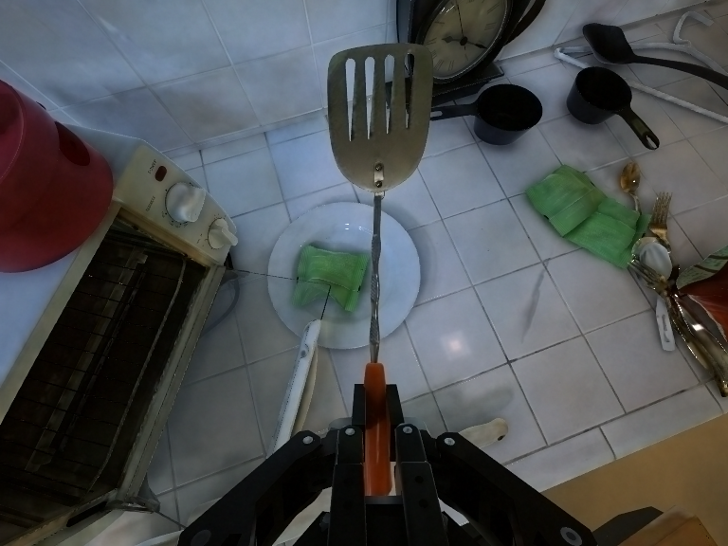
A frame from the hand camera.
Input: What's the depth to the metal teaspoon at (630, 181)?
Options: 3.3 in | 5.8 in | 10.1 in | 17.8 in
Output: 17.8 in
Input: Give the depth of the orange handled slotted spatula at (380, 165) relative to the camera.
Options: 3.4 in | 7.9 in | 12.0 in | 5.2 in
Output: 7.9 in
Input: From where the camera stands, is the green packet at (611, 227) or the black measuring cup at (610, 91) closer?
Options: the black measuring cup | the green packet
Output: the green packet
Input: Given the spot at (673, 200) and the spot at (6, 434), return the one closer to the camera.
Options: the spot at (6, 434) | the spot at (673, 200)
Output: the spot at (6, 434)
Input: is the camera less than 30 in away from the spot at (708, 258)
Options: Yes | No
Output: Yes
